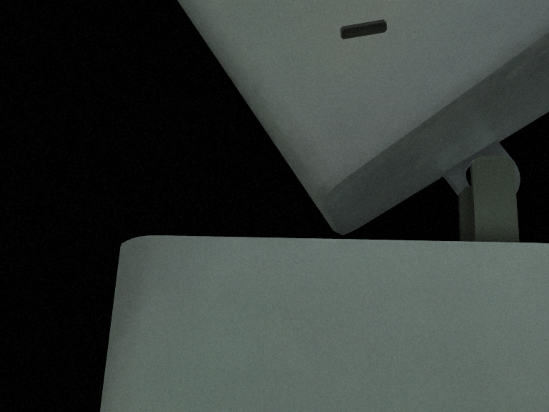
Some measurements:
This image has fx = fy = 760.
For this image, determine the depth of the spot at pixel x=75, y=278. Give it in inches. 5.3 inches
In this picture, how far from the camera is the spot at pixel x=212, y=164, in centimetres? 14.1 centimetres
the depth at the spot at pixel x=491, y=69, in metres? 0.105 metres
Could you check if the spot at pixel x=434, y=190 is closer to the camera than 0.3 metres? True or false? true
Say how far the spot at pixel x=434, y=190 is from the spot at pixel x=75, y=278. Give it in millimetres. 66 millimetres
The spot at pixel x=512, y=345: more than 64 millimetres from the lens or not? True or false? true
